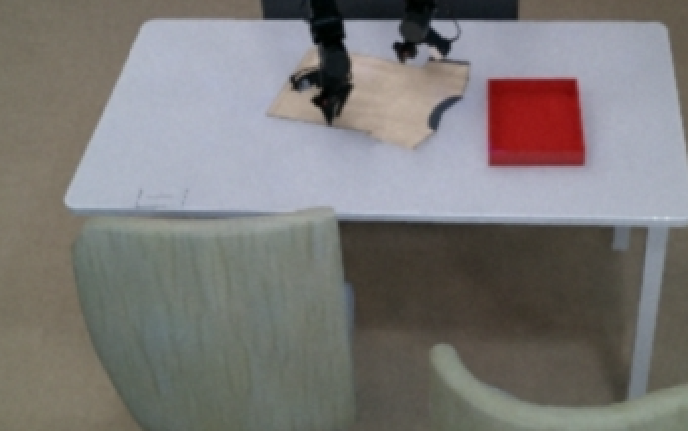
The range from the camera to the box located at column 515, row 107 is 2.82 m.
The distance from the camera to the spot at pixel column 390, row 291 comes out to 3.44 m.
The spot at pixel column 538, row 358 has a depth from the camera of 3.20 m.
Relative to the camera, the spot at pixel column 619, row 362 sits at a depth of 3.17 m.
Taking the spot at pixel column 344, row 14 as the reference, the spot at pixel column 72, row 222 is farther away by 0.57 m.
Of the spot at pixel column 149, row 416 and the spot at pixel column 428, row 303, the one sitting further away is the spot at pixel column 428, row 303.
